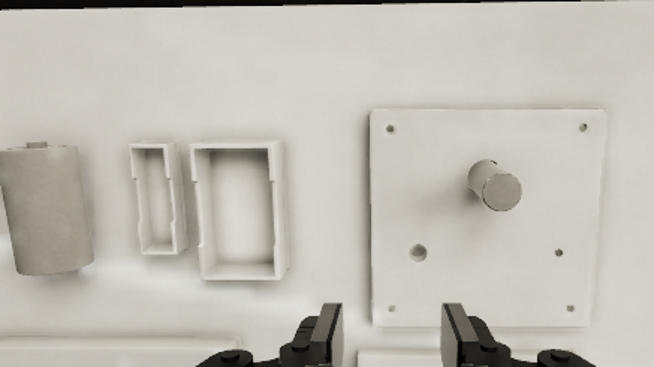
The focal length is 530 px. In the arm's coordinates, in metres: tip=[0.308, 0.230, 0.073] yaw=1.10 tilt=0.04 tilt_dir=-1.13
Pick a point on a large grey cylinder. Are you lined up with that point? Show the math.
Large grey cylinder: pixel (53, 189)
Going straight down, the gripper lands at: (393, 267)
Offset right in the image ≈ -0.154 m
Offset up in the image ≈ 0.043 m
Image right, in the arm's axes = (cos(yaw), sin(yaw)) = (cos(1.10), sin(1.10)) = (0.454, 0.891)
Image up, in the arm's axes = (-sin(yaw), cos(yaw)) = (-0.891, 0.454)
Move = offset right × image right + offset up × image up = -0.154 × (0.454, 0.891) + 0.043 × (-0.891, 0.454) = (-0.108, -0.118) m
Goal = tip + move = (0.308, 0.230) + (-0.108, -0.118) = (0.200, 0.112) m
Length of the move = √((-0.108)² + (-0.118)²) = 0.160 m
Lined up (within 0.02 m)? 0.160 ≥ 0.02, so no
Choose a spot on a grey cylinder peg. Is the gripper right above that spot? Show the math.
Grey cylinder peg: pixel (493, 184)
Going straight down, the gripper lands at: (393, 267)
Offset right in the image ≈ 0.040 m
Offset up in the image ≈ 0.049 m
Image right, in the arm's axes = (cos(yaw), sin(yaw)) = (cos(1.10), sin(1.10)) = (0.454, 0.891)
Image up, in the arm's axes = (-sin(yaw), cos(yaw)) = (-0.891, 0.454)
Move = offset right × image right + offset up × image up = 0.040 × (0.454, 0.891) + 0.049 × (-0.891, 0.454) = (-0.025, 0.058) m
Goal = tip + move = (0.308, 0.230) + (-0.025, 0.058) = (0.283, 0.288) m
Length of the move = √((-0.025)² + 0.058²) = 0.063 m
Lined up (within 0.02 m)? 0.063 ≥ 0.02, so no
